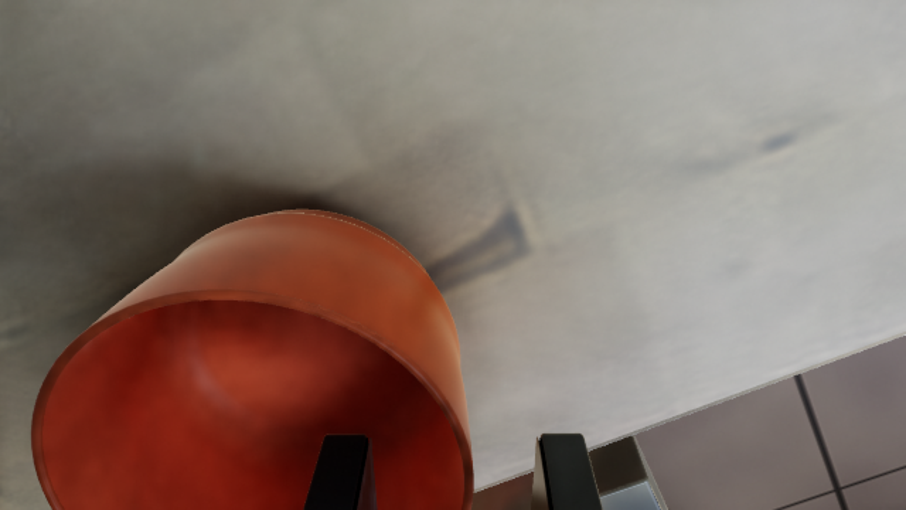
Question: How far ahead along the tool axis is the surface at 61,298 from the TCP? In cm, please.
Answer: 4.7 cm.

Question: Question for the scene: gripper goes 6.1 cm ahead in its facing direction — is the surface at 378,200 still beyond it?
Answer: No.

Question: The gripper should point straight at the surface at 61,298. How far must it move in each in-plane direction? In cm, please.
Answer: Left 9.3 cm, up 1.1 cm.

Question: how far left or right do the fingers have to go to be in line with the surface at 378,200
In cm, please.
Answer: Left 1.6 cm.

